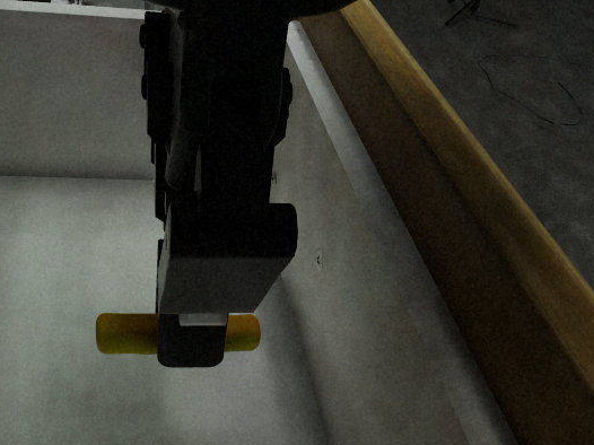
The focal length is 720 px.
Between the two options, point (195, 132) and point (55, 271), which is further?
point (55, 271)

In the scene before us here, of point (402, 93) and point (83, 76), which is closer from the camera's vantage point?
point (402, 93)

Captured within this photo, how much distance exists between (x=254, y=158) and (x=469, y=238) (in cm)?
7.4

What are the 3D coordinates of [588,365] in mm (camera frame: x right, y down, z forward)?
(60, 30, 153)

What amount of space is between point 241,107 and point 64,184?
10.16 inches

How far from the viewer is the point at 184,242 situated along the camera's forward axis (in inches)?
5.64

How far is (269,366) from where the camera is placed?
30.3 centimetres

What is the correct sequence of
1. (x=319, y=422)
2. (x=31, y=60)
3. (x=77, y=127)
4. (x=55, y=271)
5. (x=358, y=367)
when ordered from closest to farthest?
1. (x=358, y=367)
2. (x=319, y=422)
3. (x=55, y=271)
4. (x=31, y=60)
5. (x=77, y=127)

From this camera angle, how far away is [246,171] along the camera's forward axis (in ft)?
0.49

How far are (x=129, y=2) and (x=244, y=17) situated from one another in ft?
5.27

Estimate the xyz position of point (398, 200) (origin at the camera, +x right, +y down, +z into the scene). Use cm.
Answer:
(3.4, -0.7, 24.6)

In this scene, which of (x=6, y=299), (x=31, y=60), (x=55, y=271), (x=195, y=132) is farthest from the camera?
(x=31, y=60)

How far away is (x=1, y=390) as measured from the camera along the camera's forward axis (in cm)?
26.8

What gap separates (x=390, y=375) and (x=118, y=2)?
1580mm

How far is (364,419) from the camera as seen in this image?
0.24 meters

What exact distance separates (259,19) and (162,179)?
56mm

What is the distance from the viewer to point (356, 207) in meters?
0.25

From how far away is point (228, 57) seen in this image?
0.15m

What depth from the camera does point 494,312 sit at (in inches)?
7.24

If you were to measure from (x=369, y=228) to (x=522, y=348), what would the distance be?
76 mm

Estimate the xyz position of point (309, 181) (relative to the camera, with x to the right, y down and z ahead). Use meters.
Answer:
(0.005, -0.017, 0.307)

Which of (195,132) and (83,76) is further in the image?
(83,76)

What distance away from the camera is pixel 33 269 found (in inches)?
12.87
